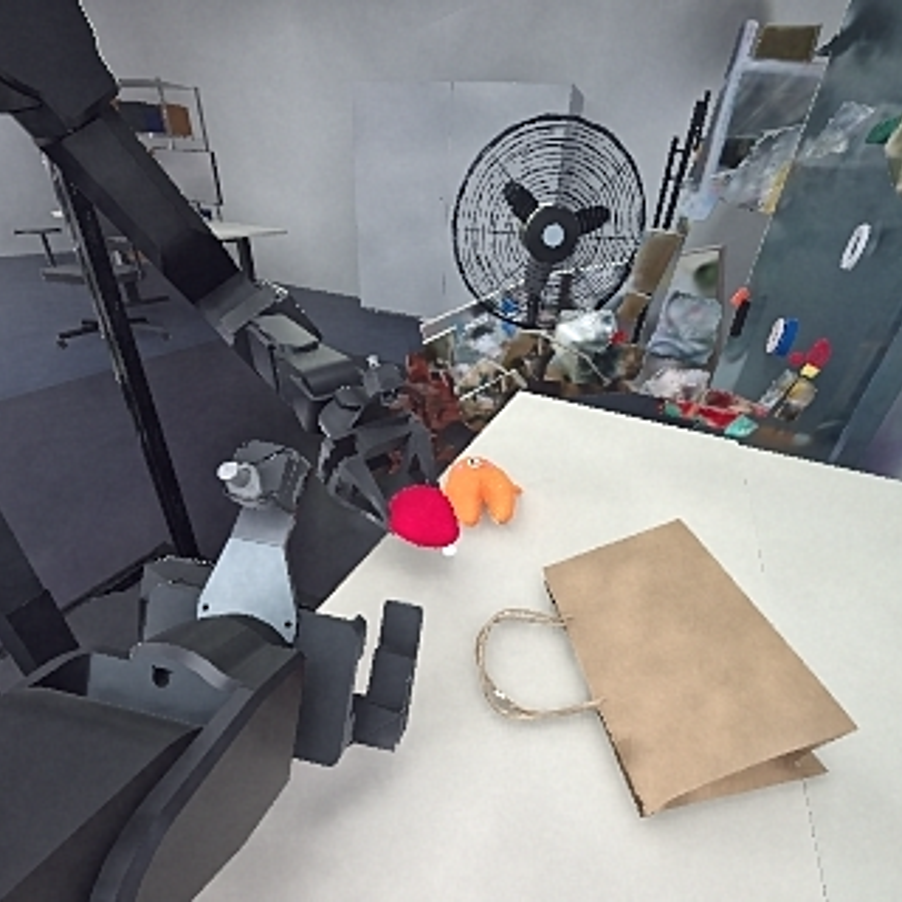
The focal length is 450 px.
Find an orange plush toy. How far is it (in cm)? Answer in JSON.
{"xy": [466, 483], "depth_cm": 55.0}
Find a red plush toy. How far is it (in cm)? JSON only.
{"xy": [424, 520], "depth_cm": 40.4}
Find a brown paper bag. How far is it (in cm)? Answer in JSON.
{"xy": [686, 692], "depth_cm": 33.3}
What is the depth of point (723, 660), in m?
0.341
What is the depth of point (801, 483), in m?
0.688
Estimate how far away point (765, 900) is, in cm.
26.6
